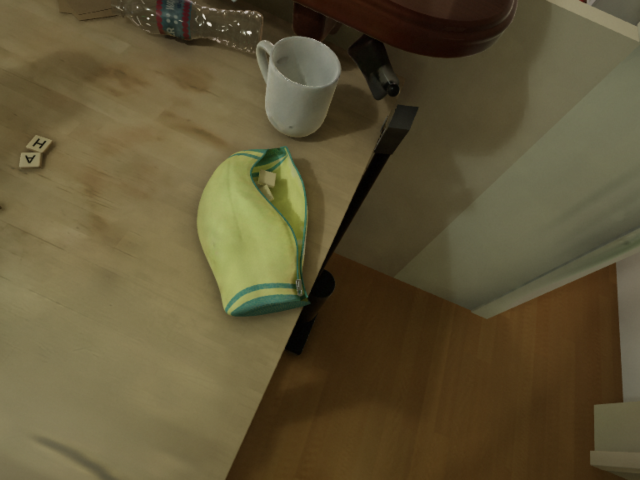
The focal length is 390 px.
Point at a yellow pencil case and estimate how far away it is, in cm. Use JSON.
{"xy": [250, 281], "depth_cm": 36.8}
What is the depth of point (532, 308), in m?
1.583
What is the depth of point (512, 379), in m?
1.426
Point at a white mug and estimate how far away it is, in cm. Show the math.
Location: (313, 67)
Edge pixels: (265, 91), (338, 79)
Size in the image = √((338 − 265)² + (91 − 79)²) = 74 px
Physical size ≈ 8.9 cm
Depth = focal length × physical size / size in the image = 390 × 8.9 / 74 = 46.9 cm
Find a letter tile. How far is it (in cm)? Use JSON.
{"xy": [32, 160], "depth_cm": 41.4}
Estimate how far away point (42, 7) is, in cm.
51.6
